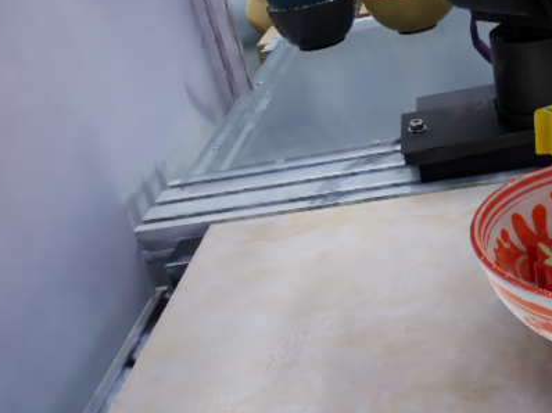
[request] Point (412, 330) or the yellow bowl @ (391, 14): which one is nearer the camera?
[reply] point (412, 330)
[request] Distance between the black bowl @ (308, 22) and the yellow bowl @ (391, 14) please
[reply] approximately 0.104 m
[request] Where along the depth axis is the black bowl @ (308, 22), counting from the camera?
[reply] approximately 0.804 m
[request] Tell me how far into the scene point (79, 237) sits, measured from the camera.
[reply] approximately 0.442 m
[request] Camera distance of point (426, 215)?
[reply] approximately 0.416 m
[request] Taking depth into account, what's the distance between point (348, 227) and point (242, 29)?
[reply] approximately 1.462 m
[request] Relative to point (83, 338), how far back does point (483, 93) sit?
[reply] approximately 0.094 m
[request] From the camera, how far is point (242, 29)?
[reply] approximately 1.799 m
